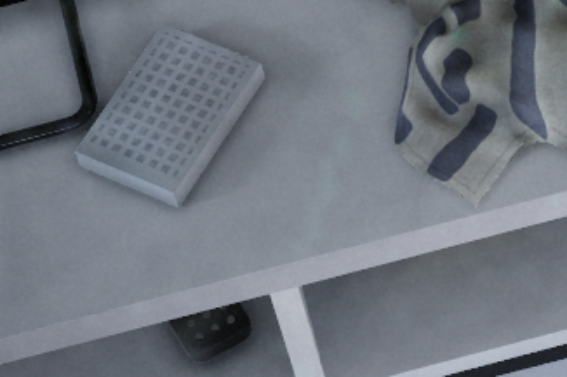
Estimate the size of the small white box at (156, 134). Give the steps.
Real size ≈ 12.8 cm
Endpoints: (123, 184), (216, 45)
Apparent size = √((216 - 123)² + (184 - 45)²) = 167 px
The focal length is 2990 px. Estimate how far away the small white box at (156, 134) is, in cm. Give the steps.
Depth = focal length · real size / apparent size = 2990 · 12.8 / 167 = 229.2 cm
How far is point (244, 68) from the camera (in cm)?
220.5
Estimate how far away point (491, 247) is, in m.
2.375
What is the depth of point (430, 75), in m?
2.193
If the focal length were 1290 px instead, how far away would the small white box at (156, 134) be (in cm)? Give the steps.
Depth = focal length · real size / apparent size = 1290 · 12.8 / 167 = 98.9 cm
